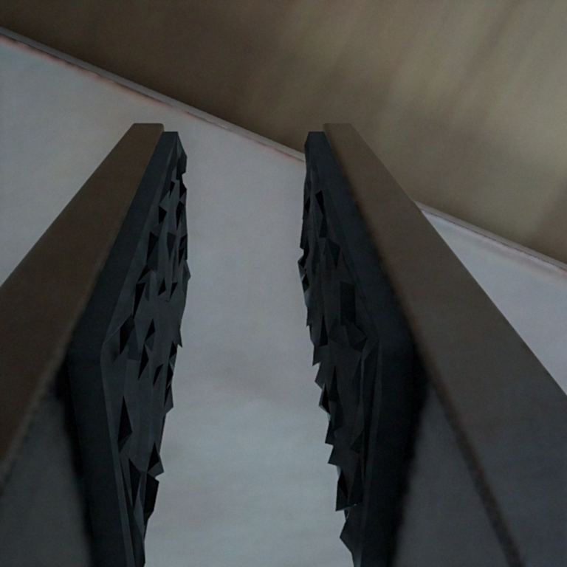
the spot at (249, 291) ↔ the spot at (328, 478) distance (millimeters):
54
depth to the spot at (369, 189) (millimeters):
61
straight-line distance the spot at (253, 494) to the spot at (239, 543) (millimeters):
15
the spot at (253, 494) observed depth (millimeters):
157
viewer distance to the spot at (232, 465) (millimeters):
153
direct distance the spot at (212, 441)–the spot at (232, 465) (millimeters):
9
